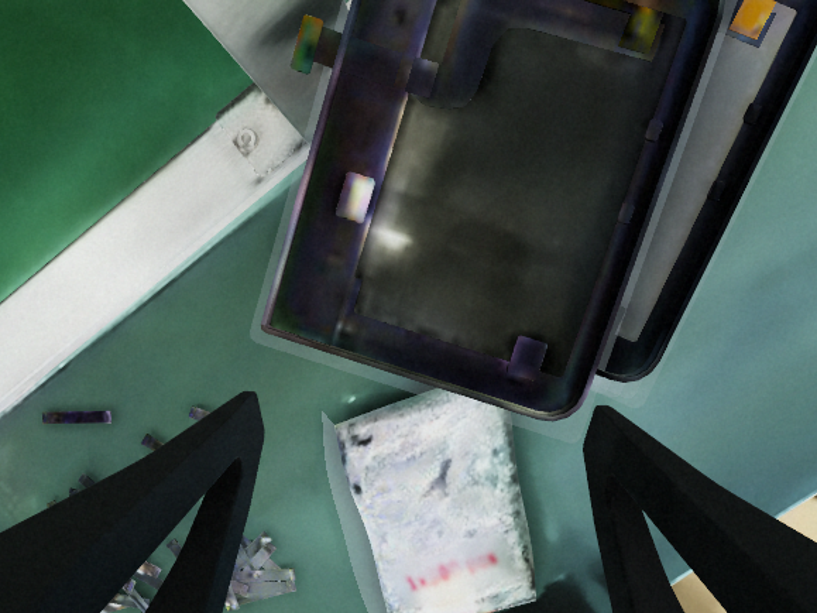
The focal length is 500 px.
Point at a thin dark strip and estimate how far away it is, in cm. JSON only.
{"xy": [67, 417], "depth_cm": 30.4}
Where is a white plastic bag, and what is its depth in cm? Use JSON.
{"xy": [443, 557], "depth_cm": 28.3}
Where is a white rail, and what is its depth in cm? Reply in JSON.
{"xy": [134, 226], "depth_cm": 29.3}
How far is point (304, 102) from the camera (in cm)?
23.4
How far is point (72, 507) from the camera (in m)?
0.07
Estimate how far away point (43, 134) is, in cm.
29.8
